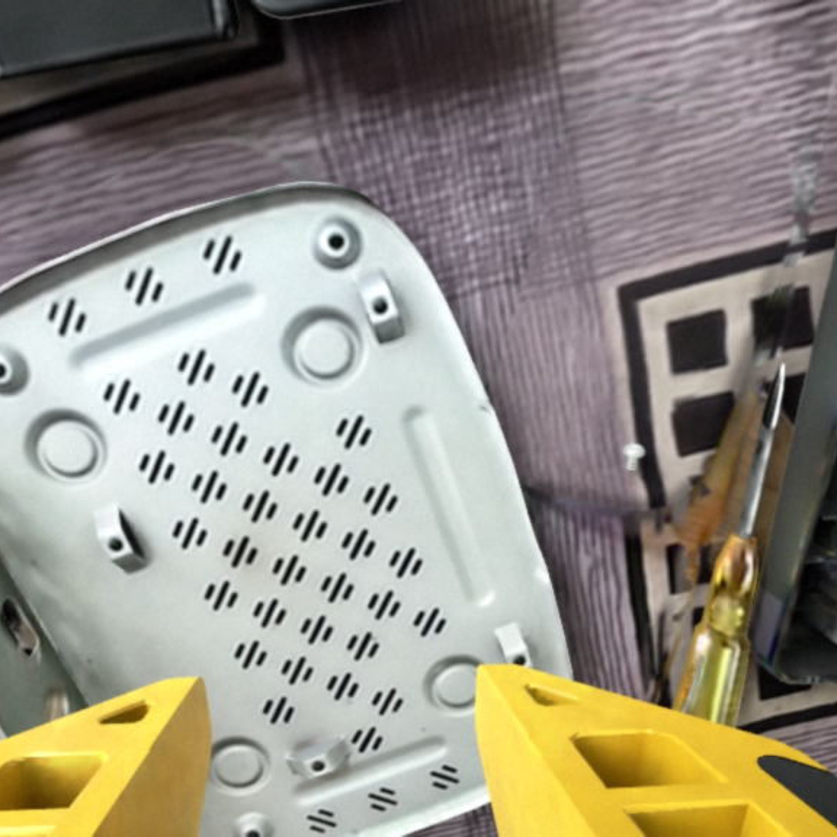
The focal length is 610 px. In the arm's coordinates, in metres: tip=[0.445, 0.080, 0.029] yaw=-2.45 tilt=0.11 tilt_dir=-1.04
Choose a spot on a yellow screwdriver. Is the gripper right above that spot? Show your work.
Yellow screwdriver: pixel (731, 611)
Where the gripper would land: (332, 522)
Offset right in the picture ≈ 0.100 m
Offset up in the picture ≈ -0.028 m
Picture right, in the arm's axes = (cos(yaw), sin(yaw)) = (cos(-2.45), sin(-2.45)) = (-0.770, -0.638)
Picture up, in the arm's axes = (-sin(yaw), cos(yaw)) = (0.638, -0.770)
Move = offset right × picture right + offset up × picture up = 0.100 × (-0.770, -0.638) + (-0.028) × (0.638, -0.770) = (-0.095, -0.042) m
New position = tip + move = (0.445, 0.080) + (-0.095, -0.042) = (0.350, 0.038) m
Length of the move = √((-0.095)² + (-0.042)²) = 0.104 m
Lined up (within 0.02 m)? 0.104 ≥ 0.02, so no
